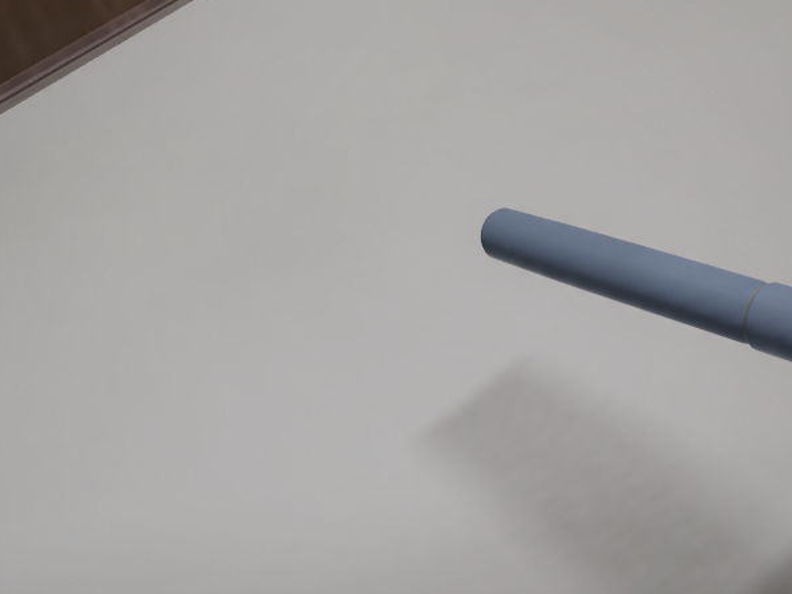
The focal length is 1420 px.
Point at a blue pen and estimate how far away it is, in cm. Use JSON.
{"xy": [540, 245], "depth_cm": 31.9}
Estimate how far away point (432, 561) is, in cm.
35.3
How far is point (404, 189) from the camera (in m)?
0.437
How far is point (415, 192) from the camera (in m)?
0.436
